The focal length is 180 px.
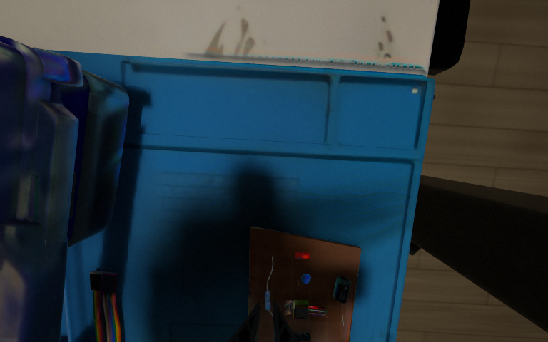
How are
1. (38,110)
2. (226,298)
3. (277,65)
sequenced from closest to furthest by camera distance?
1. (38,110)
2. (277,65)
3. (226,298)

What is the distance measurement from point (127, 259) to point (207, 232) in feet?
0.193

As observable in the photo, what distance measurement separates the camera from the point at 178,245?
11.9 cm

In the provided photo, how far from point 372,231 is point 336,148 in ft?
0.201

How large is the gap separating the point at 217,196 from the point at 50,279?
0.244ft

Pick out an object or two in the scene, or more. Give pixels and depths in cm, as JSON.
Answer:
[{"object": "small electronic component", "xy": [292, 308], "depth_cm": 11.8}, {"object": "black capacitor", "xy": [344, 285], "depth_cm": 11.0}, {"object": "rainbow ribbon cable", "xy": [100, 283], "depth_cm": 11.7}]

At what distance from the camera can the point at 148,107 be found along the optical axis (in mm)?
108

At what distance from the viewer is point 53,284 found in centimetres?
7.3

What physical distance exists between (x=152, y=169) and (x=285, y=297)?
0.399ft

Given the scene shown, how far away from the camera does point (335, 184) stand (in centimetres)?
11.4

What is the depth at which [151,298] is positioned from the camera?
12.3 centimetres

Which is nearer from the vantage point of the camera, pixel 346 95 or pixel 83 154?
pixel 83 154

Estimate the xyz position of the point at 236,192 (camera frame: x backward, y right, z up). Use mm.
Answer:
(-114, -24, -14)

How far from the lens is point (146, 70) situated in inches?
4.14

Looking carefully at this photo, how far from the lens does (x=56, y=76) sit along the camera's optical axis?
6.1 centimetres

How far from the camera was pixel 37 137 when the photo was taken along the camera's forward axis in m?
0.063

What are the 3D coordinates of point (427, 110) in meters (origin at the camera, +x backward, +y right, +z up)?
(-0.106, 0.092, 0.036)
